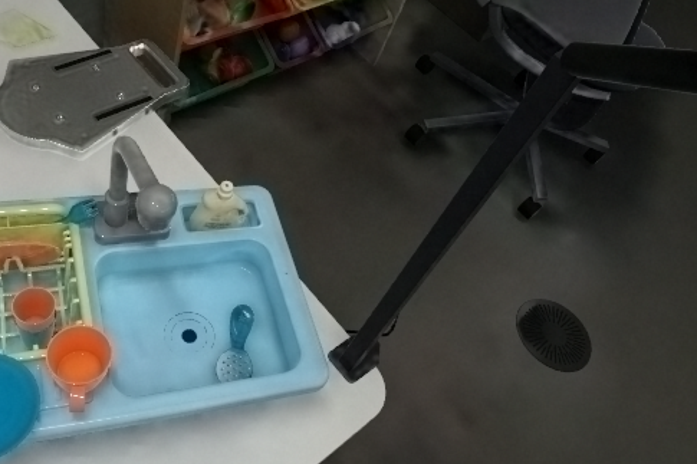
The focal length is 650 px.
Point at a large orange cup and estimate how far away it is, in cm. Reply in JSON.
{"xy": [86, 354], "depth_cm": 62.4}
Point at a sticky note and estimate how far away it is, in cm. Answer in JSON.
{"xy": [17, 28], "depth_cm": 101.0}
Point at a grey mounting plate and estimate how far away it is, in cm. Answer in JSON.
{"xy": [72, 102], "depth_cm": 92.0}
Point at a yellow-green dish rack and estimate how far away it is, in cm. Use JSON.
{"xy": [35, 230], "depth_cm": 69.8}
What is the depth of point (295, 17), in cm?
192.4
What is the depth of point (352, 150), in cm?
196.6
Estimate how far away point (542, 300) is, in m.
1.779
